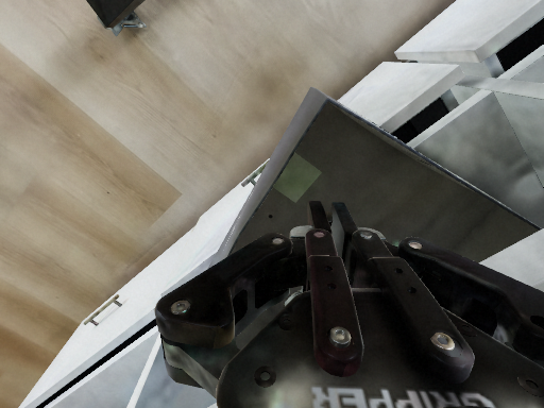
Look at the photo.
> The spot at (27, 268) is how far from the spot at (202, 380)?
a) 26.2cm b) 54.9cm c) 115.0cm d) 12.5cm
c)
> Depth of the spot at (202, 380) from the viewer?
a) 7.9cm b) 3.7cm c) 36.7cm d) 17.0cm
a)
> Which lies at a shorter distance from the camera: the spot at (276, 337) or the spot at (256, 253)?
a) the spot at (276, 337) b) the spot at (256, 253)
a)
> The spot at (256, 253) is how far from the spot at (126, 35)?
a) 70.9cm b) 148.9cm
a)
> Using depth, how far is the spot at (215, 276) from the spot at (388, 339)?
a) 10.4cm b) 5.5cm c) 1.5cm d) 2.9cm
b)
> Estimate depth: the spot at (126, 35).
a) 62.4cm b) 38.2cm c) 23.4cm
a)
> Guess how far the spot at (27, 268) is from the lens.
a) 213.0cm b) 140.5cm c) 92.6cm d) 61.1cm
c)
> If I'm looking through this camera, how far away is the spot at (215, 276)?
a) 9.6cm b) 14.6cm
a)
